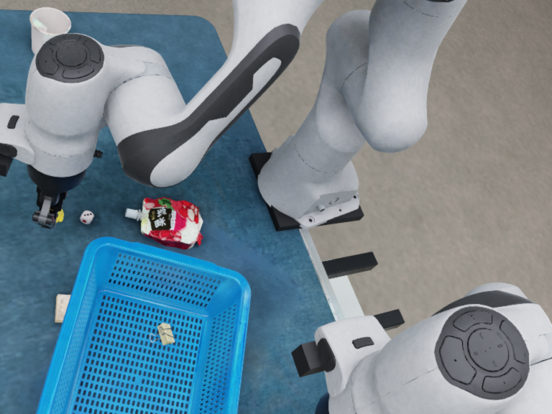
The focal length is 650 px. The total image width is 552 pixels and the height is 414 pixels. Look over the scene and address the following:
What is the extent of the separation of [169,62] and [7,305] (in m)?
0.622

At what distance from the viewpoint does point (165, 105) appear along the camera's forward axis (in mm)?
750

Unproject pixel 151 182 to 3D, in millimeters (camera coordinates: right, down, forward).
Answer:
(-145, -28, 758)

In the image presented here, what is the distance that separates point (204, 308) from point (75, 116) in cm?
46.9

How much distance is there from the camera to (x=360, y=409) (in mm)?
541

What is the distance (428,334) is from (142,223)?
0.741 metres

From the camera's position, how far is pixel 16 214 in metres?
1.062

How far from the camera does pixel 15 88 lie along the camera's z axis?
46.71 inches

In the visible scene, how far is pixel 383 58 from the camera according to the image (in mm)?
934

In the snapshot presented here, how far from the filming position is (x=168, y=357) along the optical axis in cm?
103.6

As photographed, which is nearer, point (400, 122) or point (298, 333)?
point (400, 122)

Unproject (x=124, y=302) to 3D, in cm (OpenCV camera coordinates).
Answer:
(-24.5, 15.4, 105.4)

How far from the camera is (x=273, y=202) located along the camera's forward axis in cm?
125.5

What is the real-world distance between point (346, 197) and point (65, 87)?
72.3 centimetres

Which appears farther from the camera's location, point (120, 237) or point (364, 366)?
point (120, 237)

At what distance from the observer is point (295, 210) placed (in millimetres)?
1247

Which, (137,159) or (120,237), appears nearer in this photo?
(137,159)
